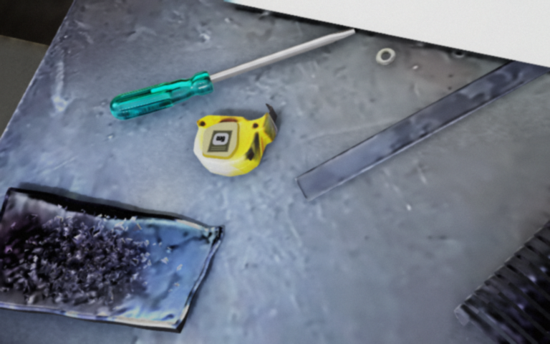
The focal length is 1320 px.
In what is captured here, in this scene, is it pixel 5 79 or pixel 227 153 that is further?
pixel 5 79

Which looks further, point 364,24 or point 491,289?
point 364,24

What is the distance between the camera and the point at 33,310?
3.578ft

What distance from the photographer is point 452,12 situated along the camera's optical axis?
1.073 meters

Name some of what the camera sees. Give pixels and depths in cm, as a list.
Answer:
- small off-white ring (387,63): 113.3 cm
- yellow tape measure (217,143): 110.8 cm
- grey ruler (415,129): 109.0 cm
- green screwdriver (171,94): 116.1 cm
- dark rectangular slab (58,273): 110.8 cm

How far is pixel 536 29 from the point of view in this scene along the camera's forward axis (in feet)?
3.425

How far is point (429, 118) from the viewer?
3.582 ft

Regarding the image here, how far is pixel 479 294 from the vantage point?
3.238 ft

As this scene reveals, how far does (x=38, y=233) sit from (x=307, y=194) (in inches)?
9.35

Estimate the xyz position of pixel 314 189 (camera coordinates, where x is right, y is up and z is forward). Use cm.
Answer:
(3.2, -1.4, 108.8)

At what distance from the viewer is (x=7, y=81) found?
2.054 m

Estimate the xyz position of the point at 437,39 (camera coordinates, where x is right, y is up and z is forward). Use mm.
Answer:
(137, 112, 1118)

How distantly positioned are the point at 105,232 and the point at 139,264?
0.048 metres

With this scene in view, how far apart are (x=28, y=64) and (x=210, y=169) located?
1.010m

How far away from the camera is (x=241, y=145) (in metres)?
1.104

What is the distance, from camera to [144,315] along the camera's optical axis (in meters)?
1.058

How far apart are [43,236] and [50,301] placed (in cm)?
6.7
